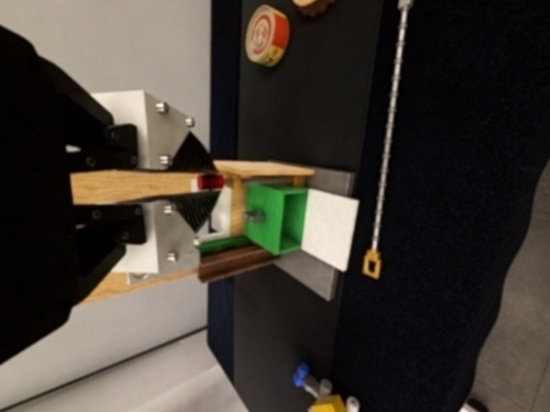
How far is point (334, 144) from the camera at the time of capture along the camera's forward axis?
0.316m

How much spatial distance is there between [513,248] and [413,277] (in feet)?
0.445

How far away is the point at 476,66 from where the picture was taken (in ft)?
0.663

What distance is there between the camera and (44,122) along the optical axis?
0.062m

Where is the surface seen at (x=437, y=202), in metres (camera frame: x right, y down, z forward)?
(0.160, -0.003, 0.233)

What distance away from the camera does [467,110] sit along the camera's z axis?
0.209 m

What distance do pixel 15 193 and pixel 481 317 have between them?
1.214ft

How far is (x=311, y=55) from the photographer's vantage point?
13.07 inches

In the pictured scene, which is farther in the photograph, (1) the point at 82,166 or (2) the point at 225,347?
(2) the point at 225,347

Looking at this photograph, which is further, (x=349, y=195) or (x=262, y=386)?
(x=262, y=386)

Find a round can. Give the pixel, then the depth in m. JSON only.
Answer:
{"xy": [270, 31], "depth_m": 0.351}

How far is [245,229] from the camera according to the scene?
37.6 cm

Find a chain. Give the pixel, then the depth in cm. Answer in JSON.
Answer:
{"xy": [404, 3], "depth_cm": 23.2}

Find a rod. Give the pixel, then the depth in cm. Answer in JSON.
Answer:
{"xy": [210, 185], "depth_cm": 25.1}

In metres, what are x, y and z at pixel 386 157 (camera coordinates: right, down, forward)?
(0.123, -0.054, 0.259)

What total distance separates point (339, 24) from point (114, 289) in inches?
17.28

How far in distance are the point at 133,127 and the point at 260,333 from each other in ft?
1.654

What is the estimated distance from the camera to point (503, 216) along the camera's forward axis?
0.198m

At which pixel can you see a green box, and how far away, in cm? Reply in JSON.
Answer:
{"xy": [277, 230], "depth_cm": 31.4}

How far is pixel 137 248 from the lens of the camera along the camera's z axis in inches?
5.08

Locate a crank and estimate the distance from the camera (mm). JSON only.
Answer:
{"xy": [325, 391], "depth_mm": 347}

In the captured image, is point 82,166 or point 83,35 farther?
point 83,35
